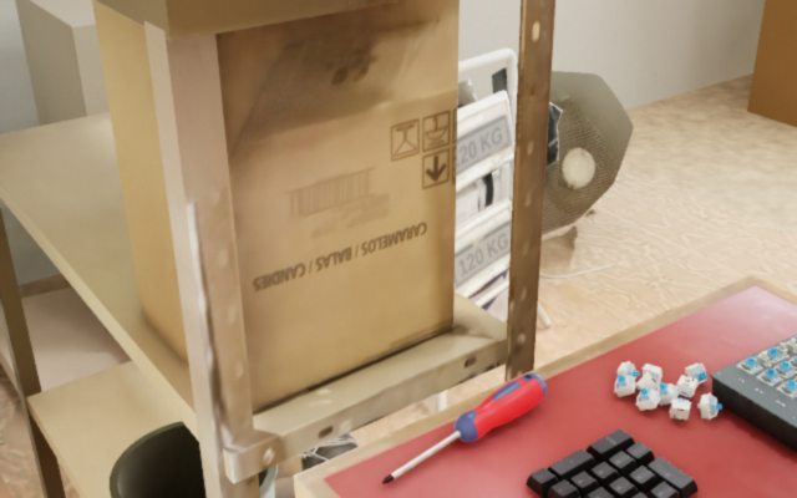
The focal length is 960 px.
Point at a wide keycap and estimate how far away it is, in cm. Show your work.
Location: (671, 477)
Endpoints: (650, 463), (694, 492)
Size in pixels = √((694 − 650)² + (492 − 463)²) = 53 px
Real size ≈ 3.6 cm
Depth = focal length × real size ÷ size in pixels = 960 × 3.6 ÷ 53 = 65.2 cm
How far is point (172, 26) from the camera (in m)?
0.641
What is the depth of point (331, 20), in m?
0.762
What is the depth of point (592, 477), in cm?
69.4
